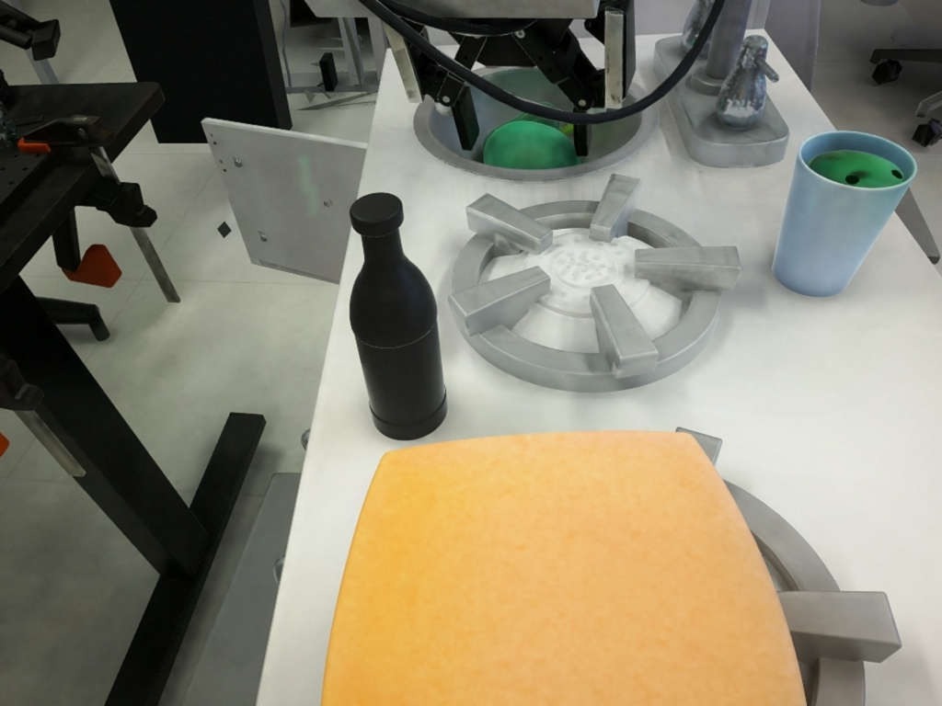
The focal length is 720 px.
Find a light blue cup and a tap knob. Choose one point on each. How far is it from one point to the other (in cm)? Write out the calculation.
Light blue cup: at (826, 266), depth ≈ 33.2 cm
Tap knob: at (749, 96), depth ≈ 41.6 cm
Difference across the image ≈ 10.9 cm
Depth difference = 41.6 − 33.2 = 8.4 cm
Total distance = √(difference across the image² + depth difference²) = √(10.9² + 8.4²) = 13.8 cm
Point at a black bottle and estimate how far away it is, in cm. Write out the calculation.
Location: (405, 328)
Edges: (349, 321), (437, 311)
Apparent size = √((437 − 349)² + (321 − 311)²) = 89 px
Physical size ≈ 3.3 cm
Distance from the camera = focal length × physical size / apparent size = 720 × 3.3 / 89 = 26.7 cm
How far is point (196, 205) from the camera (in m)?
2.045
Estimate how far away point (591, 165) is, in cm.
43.6
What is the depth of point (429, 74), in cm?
45.3
